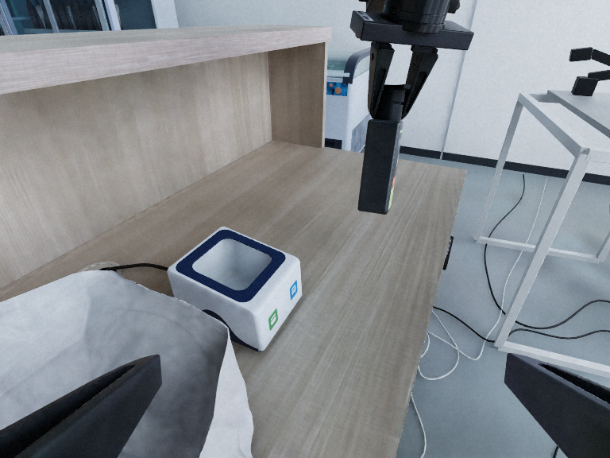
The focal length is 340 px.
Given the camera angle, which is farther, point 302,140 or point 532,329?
point 532,329

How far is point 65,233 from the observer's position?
0.479m

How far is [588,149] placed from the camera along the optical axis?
841mm

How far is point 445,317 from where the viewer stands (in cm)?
136.5

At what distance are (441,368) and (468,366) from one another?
95mm

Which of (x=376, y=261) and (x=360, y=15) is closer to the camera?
(x=360, y=15)

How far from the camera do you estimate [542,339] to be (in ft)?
4.176

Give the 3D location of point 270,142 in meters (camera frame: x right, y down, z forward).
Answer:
(-0.091, -0.227, 0.898)

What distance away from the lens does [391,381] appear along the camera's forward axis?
31.7 cm

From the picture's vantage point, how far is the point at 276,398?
0.994ft

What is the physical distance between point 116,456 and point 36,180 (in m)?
0.475

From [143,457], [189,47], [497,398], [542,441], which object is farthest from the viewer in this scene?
[497,398]

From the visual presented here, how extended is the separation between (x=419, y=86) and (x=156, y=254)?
400mm

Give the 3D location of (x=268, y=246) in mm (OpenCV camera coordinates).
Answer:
(-42, 21, 393)

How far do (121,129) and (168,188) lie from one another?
0.456 ft

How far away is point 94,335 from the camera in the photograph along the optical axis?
321mm

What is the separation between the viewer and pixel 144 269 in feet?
1.495

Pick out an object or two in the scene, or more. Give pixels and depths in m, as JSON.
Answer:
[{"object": "dark pump bottle", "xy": [376, 142], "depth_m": 0.361}, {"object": "white barcode scanner", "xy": [242, 301], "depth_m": 0.323}]
